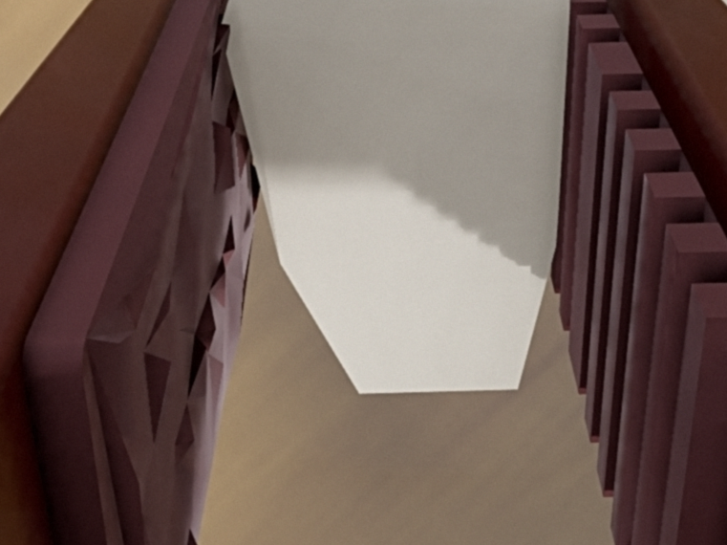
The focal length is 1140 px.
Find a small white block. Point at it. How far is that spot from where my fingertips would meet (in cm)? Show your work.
Where the fingertips would meet: pixel (398, 84), depth ≈ 8.0 cm
Small white block: pixel (366, 30), depth ≈ 6.6 cm
Forward = object depth - fingertip depth = 6.6 - 8.0 = -1.4 cm
Right of the fingertips ≈ -0.2 cm
Down from the fingertips ≈ -0.2 cm
Distance = √(forward² + right² + down²) = √((-1.4)² + (-0.2)² + (-0.2)²) = 1.4 cm
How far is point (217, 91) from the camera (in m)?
0.066
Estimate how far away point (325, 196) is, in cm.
7.1
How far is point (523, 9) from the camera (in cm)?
6.5
